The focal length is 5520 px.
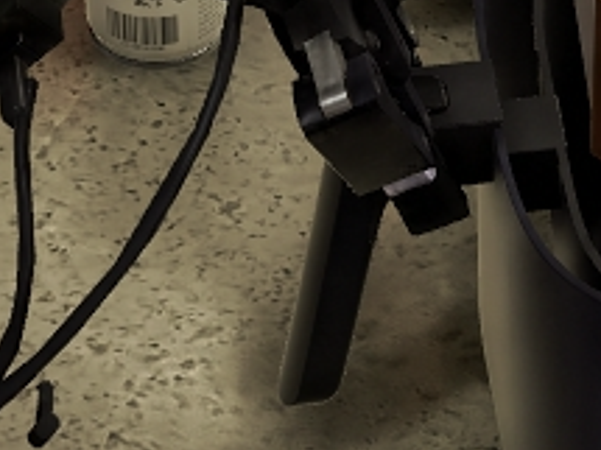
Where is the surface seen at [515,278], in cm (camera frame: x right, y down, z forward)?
(7.0, 1.7, 179.9)

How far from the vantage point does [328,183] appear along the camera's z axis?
1831 millimetres

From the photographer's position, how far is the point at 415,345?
1956mm

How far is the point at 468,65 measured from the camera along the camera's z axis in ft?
6.002

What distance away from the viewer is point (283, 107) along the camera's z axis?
6.747 feet

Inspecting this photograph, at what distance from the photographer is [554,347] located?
1777 mm

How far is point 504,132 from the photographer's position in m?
1.827

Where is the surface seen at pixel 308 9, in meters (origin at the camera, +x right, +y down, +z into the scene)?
(0.003, -0.068, 1.743)

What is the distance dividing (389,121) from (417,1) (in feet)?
1.202

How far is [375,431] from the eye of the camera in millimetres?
1922

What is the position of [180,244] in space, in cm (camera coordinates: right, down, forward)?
(-4.4, 0.7, 199.8)

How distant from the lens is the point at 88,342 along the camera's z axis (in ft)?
6.427

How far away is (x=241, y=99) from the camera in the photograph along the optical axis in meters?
2.060

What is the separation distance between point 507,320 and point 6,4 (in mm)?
235
